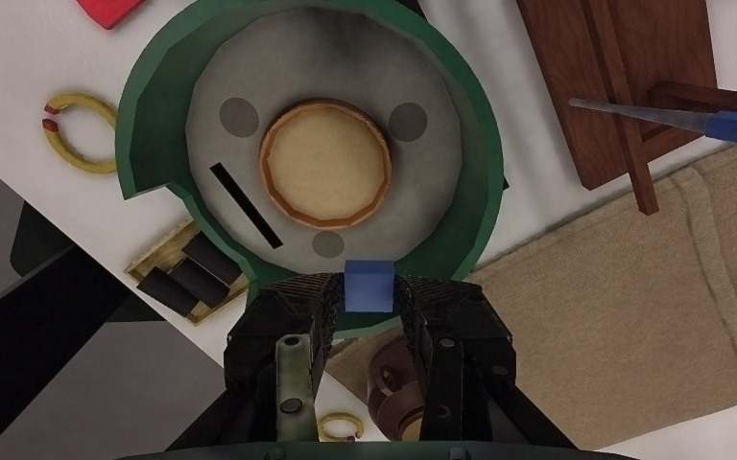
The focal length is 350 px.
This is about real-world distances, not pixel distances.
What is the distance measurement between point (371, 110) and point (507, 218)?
156 millimetres

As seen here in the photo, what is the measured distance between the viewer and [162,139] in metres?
0.178

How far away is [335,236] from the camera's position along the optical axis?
0.770ft

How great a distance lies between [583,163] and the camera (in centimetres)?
25.2

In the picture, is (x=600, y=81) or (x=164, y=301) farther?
(x=164, y=301)

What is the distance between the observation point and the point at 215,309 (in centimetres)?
32.3

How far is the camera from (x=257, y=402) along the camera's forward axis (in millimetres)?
87

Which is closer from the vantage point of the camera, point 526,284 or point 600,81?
point 600,81

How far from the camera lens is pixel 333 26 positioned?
176 mm

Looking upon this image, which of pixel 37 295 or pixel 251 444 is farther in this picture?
pixel 37 295

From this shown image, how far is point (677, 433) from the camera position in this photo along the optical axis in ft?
1.417

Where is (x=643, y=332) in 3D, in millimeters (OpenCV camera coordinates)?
(264, 98, 337)

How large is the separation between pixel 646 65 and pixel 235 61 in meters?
0.248

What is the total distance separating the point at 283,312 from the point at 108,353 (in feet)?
5.827

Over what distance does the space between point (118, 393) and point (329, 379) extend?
1.715 meters

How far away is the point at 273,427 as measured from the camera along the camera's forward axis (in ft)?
0.231

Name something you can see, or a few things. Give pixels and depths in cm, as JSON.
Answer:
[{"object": "blue block", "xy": [367, 277], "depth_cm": 16.7}, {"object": "long thin utensil", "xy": [724, 125], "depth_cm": 12.9}, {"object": "small round disc", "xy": [339, 145], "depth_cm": 20.1}, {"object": "ring", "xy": [50, 128], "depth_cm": 24.6}]

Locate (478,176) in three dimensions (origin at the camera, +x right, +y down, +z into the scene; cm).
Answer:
(5.5, -2.7, 17.5)
